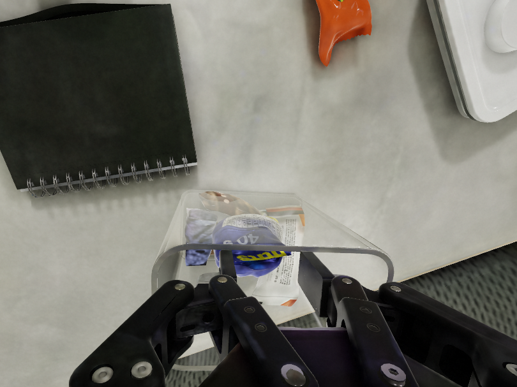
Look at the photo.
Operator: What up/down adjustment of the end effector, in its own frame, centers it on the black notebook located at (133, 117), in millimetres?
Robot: The up/down move of the end effector in its own frame that lines it up with the black notebook located at (133, 117) is 95 millimetres up.
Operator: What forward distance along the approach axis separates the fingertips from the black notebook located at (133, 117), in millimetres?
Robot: The along-axis distance from the fingertips to the black notebook located at (133, 117) works out to 113 millimetres.
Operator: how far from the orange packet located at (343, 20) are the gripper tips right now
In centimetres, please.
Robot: The Euclidean distance from the gripper fingertips to the orange packet located at (343, 20) is 22.1 centimetres.
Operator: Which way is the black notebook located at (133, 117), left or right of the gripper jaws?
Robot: The side of the gripper that the black notebook located at (133, 117) is on is the left.
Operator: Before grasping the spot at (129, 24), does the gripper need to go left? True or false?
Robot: True
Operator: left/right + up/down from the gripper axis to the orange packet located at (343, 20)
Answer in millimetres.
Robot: To line the gripper up with the orange packet located at (343, 20) in its own frame, it should move 82 millimetres right and 174 millimetres up.
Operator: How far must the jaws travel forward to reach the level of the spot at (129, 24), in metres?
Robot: The gripper's remaining advance to be level with the spot at (129, 24) is 0.105 metres.
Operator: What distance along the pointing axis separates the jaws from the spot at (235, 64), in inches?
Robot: The spot at (235, 64) lies ahead of the gripper tips, along the gripper axis, by 5.3 inches.
